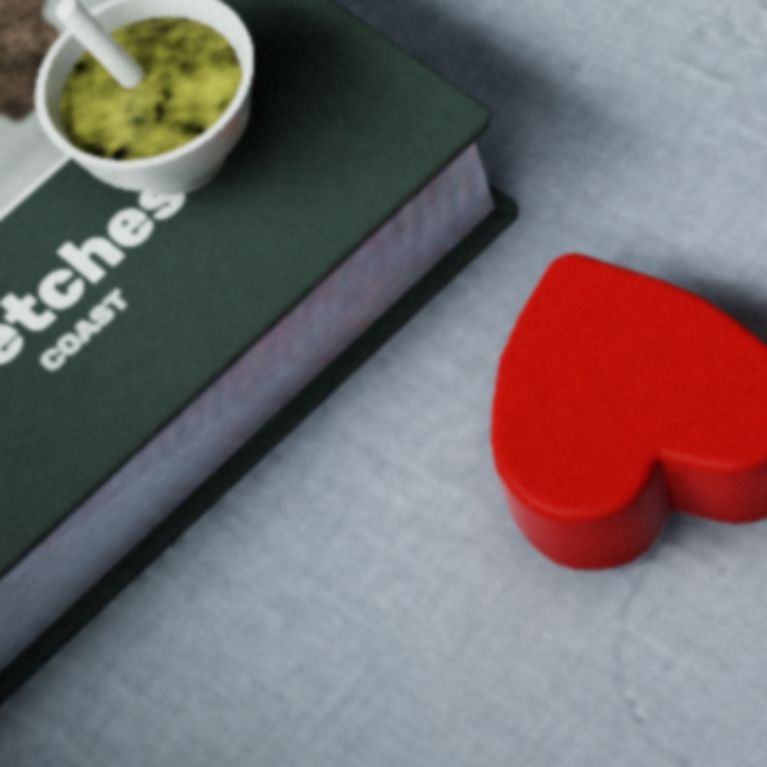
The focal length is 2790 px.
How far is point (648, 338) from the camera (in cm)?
48.6
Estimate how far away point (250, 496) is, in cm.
51.2
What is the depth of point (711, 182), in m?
0.528
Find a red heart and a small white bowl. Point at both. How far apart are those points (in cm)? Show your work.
Red heart: pixel (670, 406), depth: about 47.7 cm
Small white bowl: pixel (161, 82), depth: about 50.9 cm
Offset across the image: about 10.3 cm
Depth offset = 50.9 - 47.7 = 3.2 cm
Total distance = sqrt(offset across the image^2 + depth offset^2) = sqrt(10.3^2 + 3.2^2) = 10.8 cm
